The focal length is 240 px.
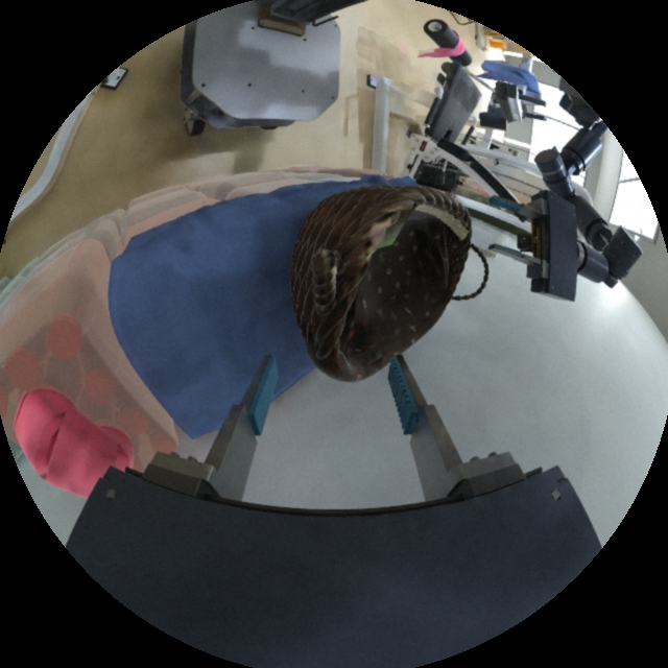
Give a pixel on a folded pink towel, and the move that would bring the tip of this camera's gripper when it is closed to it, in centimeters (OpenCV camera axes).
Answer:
(90, 445), offset (-19.1, 6.7, -4.5)

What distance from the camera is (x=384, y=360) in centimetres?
28.6

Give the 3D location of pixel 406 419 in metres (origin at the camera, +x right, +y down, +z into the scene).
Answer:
(0.035, 0.041, 0.104)

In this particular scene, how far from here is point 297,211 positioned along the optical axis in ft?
0.72

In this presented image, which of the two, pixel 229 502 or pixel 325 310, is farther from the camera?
pixel 325 310

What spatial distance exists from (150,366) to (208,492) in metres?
0.15

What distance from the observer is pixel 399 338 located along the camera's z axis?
324 mm

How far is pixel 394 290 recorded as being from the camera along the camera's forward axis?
1.252 feet

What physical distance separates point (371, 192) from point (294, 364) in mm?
232

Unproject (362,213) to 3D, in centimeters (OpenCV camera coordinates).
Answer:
(2.0, -8.4, 15.0)

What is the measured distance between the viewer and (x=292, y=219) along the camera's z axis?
0.21 m

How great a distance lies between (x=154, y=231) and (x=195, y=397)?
0.17 meters

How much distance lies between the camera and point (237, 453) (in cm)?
8.0

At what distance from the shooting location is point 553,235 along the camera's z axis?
213 millimetres

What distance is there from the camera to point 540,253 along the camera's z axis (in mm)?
241

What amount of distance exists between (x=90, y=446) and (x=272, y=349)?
0.22 meters

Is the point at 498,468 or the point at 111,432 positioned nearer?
the point at 498,468

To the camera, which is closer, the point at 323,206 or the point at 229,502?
the point at 229,502
